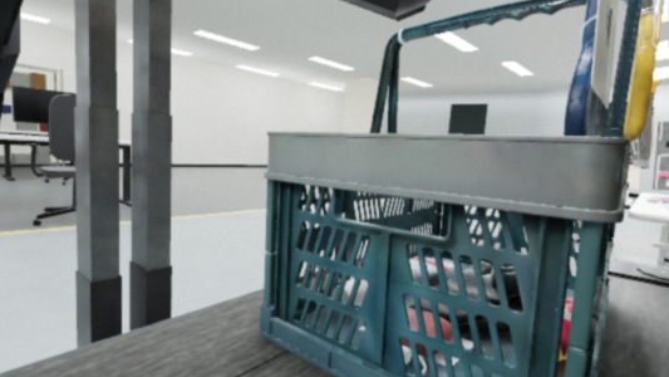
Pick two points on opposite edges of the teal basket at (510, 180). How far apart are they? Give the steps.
Actual size: about 20.2 cm
Edge pixels: (267, 182), (624, 206)
Apparent size = sqrt((624 - 267)^2 + (206 - 182)^2) = 358 px
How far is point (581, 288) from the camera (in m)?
0.145
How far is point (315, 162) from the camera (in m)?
0.223
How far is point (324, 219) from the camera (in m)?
0.231
